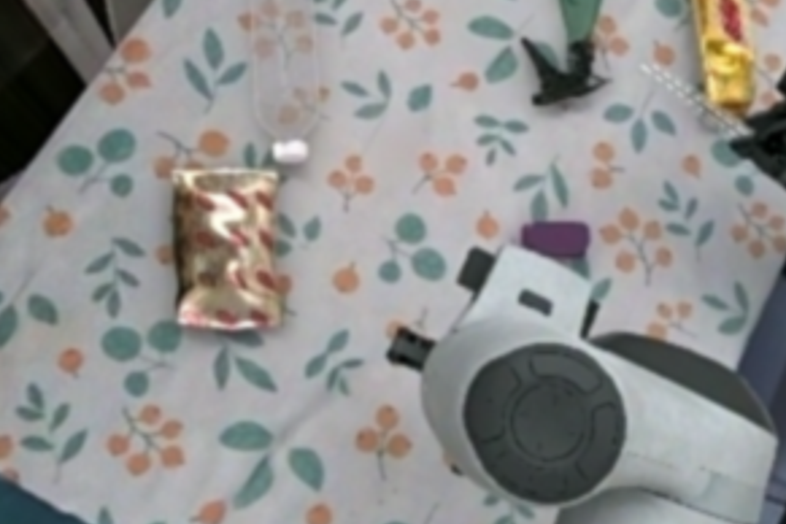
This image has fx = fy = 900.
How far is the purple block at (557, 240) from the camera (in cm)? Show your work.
Real span ≈ 6.9 cm
Edges: (521, 240), (591, 240)
Span in the image = 591 − 521 = 70 px
Depth = focal length × real span ÷ span in the image = 900 × 6.9 ÷ 70 = 88.7 cm
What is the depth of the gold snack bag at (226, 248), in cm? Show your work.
Real span ≈ 14.9 cm
Edges: (225, 167), (228, 326)
Span in the image = √((228 − 225)² + (326 − 167)²) = 159 px
Depth = focal length × real span ÷ span in the image = 900 × 14.9 ÷ 159 = 84.3 cm
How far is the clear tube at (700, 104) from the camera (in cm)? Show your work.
Real span ≈ 11.1 cm
Edges: (643, 62), (741, 135)
Span in the image = √((741 − 643)² + (135 − 62)²) = 122 px
Depth = focal length × real span ÷ span in the image = 900 × 11.1 ÷ 122 = 81.9 cm
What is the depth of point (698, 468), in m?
0.42
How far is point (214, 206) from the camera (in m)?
0.83
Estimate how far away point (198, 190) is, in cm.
83.3
